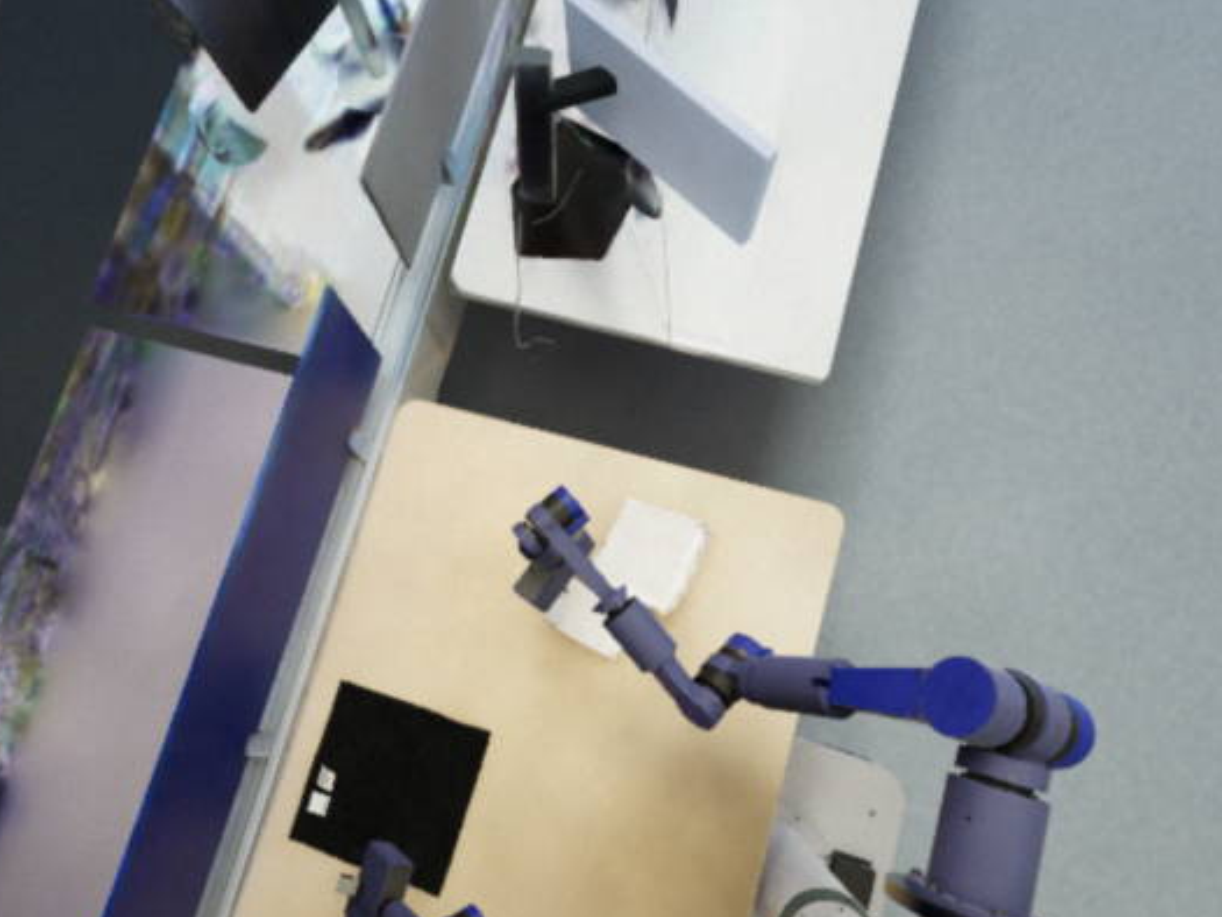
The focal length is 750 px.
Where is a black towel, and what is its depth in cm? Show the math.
Location: (392, 755)
Edge pixels: (311, 761), (465, 814)
Size in pixels = sqrt((465 - 311)^2 + (814 - 761)^2) = 163 px
Real size: about 31.0 cm
Distance from the camera = focal length * real size / size in pixels = 750 * 31.0 / 163 = 142.6 cm
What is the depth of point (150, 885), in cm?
112.0
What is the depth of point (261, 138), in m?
1.71
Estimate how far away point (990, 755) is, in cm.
75.6
